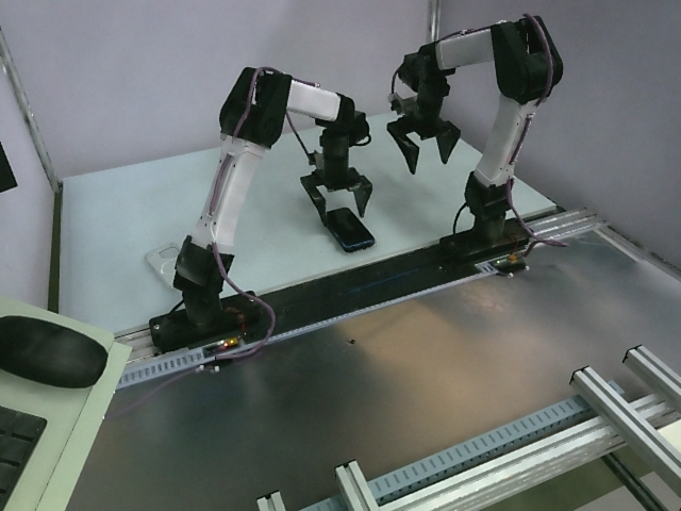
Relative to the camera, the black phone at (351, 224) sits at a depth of 122.9 centimeters.
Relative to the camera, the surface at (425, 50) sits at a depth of 109.5 centimeters.
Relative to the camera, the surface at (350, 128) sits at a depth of 113.0 centimeters.
